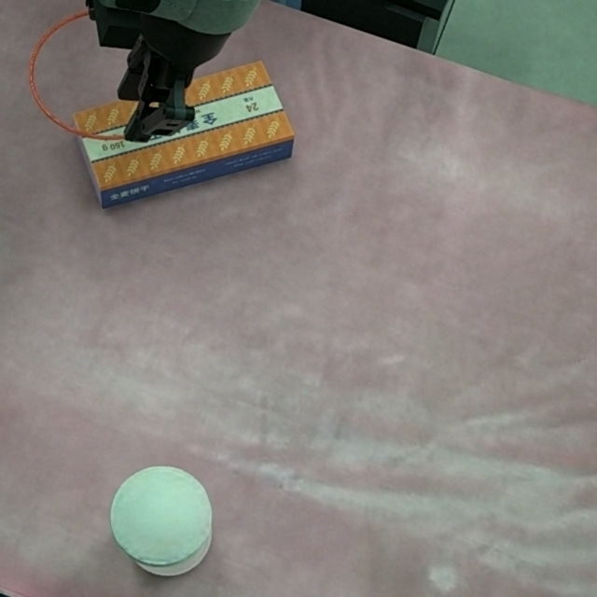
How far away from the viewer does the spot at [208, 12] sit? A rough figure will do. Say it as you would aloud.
ninety-four centimetres

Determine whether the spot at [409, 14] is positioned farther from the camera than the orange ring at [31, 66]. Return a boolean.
true

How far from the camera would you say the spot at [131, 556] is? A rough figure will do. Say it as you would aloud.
ninety-eight centimetres

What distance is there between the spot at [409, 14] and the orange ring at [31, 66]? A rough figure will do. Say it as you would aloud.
forty-four centimetres

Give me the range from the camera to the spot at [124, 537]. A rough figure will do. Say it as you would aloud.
ninety-nine centimetres

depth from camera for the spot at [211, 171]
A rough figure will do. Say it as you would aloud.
one hundred twenty-seven centimetres

